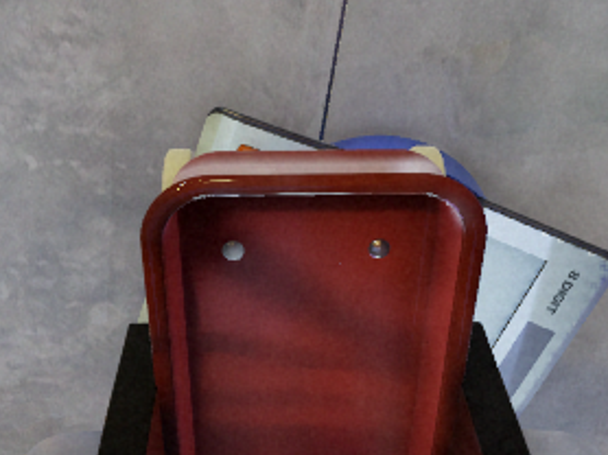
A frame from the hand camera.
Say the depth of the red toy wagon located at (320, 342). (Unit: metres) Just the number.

0.149

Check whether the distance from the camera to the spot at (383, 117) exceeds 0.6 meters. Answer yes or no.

No

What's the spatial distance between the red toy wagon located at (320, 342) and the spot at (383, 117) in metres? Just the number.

0.163

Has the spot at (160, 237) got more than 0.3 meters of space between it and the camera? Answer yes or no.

No

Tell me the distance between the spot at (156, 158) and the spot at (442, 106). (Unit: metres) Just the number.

0.104

